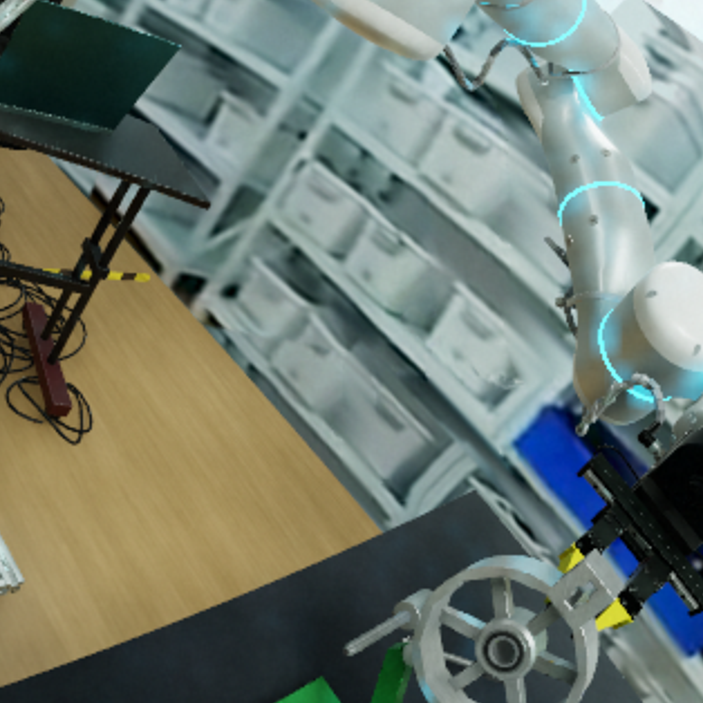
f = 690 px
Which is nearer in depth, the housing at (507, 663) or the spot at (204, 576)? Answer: the housing at (507, 663)
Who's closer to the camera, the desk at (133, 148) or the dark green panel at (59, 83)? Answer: the dark green panel
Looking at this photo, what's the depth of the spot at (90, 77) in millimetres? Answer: 1190mm
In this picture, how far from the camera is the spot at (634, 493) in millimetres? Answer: 471mm
